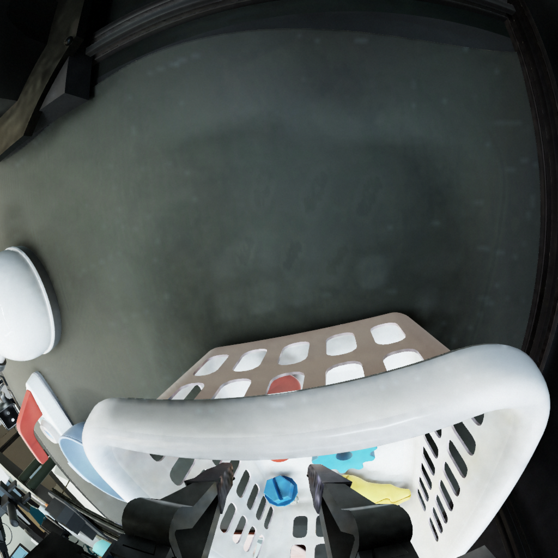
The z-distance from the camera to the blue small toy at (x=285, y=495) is 192 mm.
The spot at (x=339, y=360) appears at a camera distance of 117 mm.
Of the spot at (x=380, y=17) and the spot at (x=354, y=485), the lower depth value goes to the spot at (x=380, y=17).
